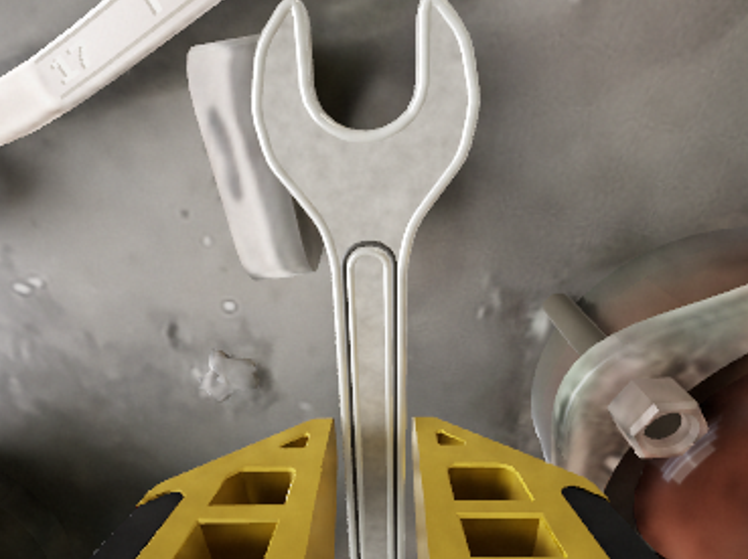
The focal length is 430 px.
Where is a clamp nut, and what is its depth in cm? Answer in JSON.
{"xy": [641, 410], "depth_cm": 8.8}
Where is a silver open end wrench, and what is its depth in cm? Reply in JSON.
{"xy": [418, 150], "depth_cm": 6.8}
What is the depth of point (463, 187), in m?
0.125
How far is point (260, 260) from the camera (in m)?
0.096
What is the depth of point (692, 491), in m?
0.106
